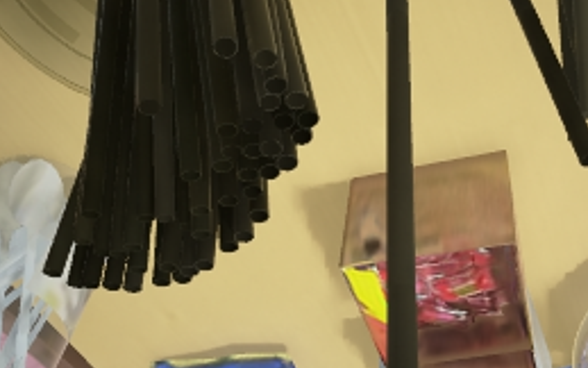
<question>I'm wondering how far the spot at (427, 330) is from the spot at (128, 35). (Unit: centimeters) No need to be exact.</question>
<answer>28</answer>
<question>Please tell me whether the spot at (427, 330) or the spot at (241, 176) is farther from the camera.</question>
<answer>spot at (427, 330)</answer>
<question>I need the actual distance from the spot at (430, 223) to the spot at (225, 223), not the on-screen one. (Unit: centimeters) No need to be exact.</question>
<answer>19</answer>
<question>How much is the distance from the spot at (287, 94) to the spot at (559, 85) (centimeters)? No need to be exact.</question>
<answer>8</answer>
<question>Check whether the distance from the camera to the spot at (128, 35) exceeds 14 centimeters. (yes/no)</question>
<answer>yes</answer>
